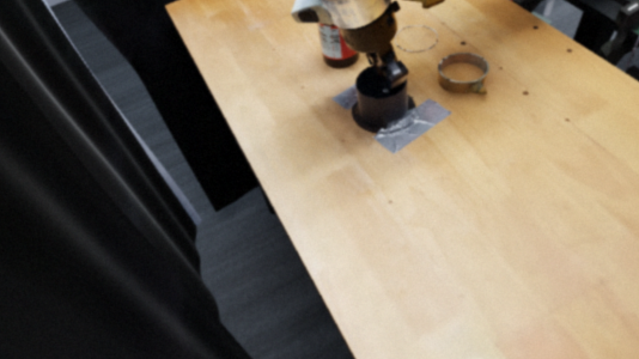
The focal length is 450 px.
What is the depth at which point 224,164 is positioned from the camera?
1515 mm

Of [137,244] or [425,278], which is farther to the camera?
[137,244]

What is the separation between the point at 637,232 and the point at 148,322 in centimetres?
67.3

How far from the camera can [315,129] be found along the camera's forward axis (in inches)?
29.63

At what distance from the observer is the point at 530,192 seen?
0.63m

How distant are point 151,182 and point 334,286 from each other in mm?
951

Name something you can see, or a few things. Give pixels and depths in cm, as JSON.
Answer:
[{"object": "tape roll", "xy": [460, 87], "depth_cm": 74.6}, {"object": "black cylindrical holder", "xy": [367, 110], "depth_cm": 71.6}]

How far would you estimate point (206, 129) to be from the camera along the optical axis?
137.5 centimetres

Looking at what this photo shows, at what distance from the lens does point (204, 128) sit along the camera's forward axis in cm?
136.6

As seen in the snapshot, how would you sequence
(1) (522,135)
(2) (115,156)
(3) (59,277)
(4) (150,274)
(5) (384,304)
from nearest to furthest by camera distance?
(3) (59,277) → (5) (384,304) → (1) (522,135) → (4) (150,274) → (2) (115,156)

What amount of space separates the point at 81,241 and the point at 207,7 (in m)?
0.66

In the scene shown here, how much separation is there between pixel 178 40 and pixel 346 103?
593mm

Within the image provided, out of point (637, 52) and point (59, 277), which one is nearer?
point (59, 277)

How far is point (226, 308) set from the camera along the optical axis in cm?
150.4

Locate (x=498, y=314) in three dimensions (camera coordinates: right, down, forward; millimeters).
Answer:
(208, 157, 539)

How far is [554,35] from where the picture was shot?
813mm

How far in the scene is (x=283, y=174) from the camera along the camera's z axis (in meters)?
0.71

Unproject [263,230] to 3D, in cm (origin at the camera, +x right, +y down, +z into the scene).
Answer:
(-20.5, 18.7, 166.6)
